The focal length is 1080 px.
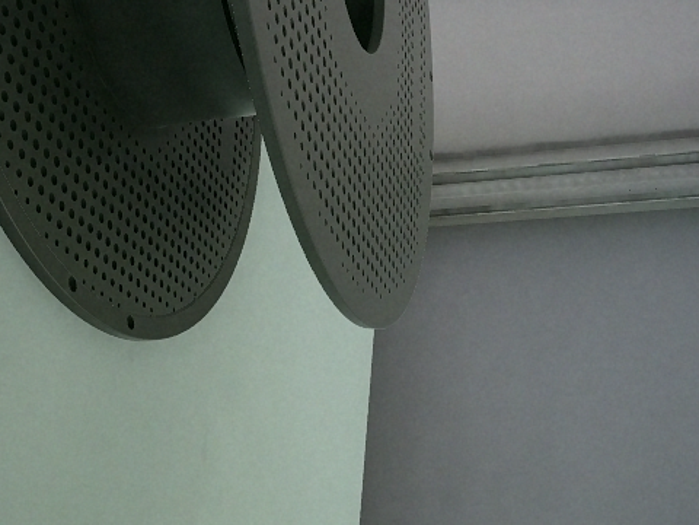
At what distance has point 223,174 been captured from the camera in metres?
0.35

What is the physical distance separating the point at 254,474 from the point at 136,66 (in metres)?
0.16

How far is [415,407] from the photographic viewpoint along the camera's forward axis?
615mm

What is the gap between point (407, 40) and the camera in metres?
0.34

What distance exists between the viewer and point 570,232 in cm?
65.2

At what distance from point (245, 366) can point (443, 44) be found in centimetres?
27.6

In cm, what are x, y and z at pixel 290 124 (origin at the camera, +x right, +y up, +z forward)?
(-1.2, 2.7, 21.2)

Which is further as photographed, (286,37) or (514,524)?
(514,524)

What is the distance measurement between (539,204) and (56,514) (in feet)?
1.48

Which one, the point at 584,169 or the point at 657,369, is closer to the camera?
the point at 657,369

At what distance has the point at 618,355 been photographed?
1.970ft

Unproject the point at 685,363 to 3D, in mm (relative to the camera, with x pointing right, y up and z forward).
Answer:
(183, -55, 588)

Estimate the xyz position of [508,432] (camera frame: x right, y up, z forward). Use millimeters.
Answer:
(88, -93, 592)

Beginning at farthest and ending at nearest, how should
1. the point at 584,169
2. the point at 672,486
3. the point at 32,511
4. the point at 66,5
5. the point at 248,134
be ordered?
the point at 584,169 > the point at 672,486 > the point at 248,134 > the point at 66,5 > the point at 32,511

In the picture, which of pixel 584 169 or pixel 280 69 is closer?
pixel 280 69

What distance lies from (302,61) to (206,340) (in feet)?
0.45

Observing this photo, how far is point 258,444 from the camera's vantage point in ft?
1.23

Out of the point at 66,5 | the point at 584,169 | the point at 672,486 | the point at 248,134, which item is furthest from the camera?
the point at 584,169

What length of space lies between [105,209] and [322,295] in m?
0.20

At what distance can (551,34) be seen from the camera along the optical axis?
0.57 m

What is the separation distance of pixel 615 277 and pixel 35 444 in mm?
450

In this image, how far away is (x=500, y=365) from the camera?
616mm

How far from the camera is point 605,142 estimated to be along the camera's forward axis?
640 millimetres
